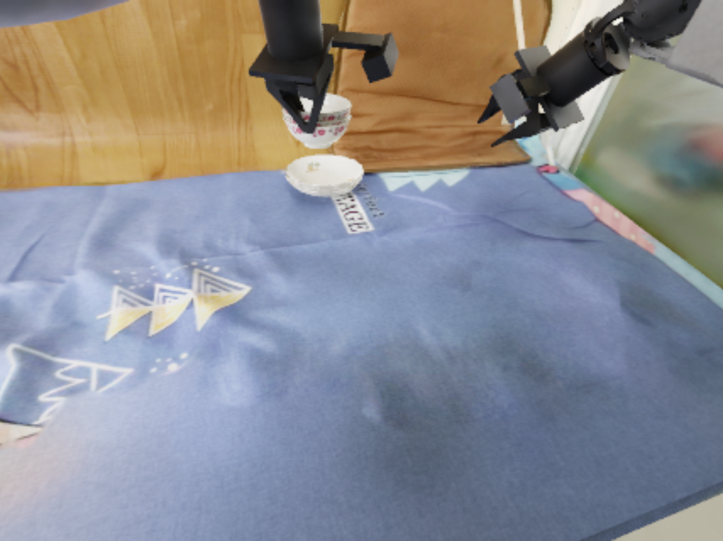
* **3D distance between the white floral plate seen at <341, 171> and the point at <327, 122>:** 127 mm
* **measured distance the point at <446, 102> to the white floral bowl seen at <327, 137>:** 312 mm
* **the white floral plate seen at <341, 171> distance to camera:** 575 mm
* **viewer distance to the point at <515, 142>:** 737 mm
* **the point at <535, 9> camera distance:** 617 mm
